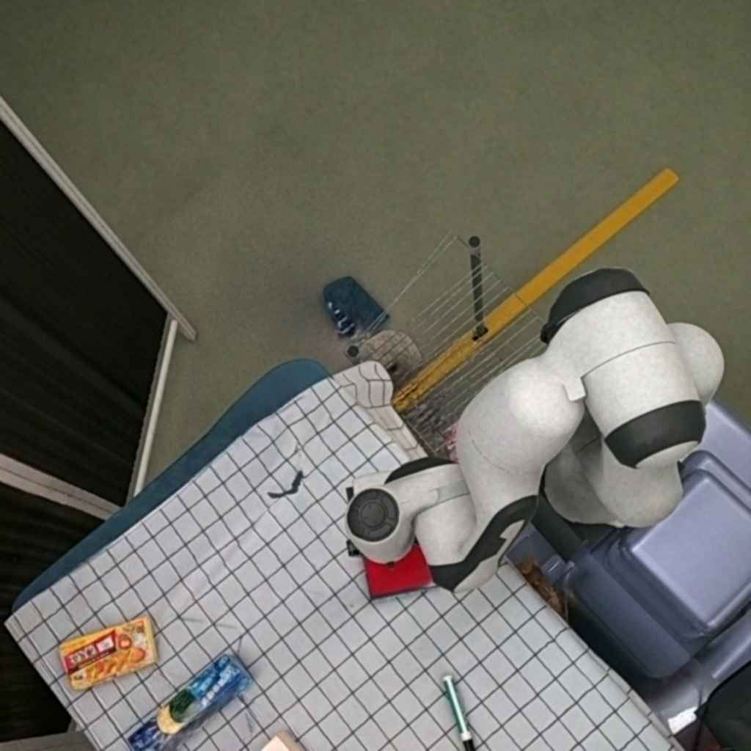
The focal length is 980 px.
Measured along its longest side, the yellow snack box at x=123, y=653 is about 16 centimetres.
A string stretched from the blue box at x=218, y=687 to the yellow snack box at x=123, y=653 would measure 19 centimetres.
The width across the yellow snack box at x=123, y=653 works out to 8 centimetres.
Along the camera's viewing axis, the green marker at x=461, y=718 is 156 centimetres out.
